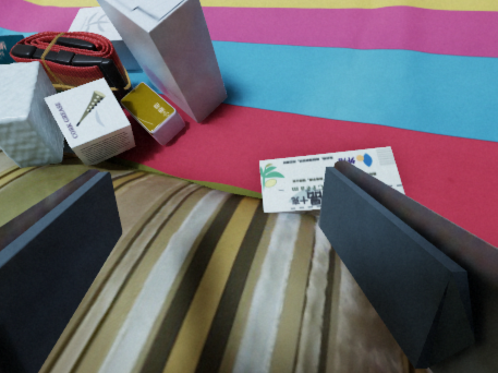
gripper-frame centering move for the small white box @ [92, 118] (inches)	left 3.2 / up 0.4
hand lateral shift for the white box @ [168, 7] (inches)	left 1.0
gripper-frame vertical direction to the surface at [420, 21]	up
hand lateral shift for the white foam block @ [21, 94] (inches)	left 4.7
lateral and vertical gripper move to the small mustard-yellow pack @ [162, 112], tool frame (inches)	left 1.6 / up 0.4
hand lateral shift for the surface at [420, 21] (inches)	right 5.9
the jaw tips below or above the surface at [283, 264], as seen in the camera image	above
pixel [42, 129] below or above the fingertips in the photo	above
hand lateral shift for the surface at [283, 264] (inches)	right 1.2
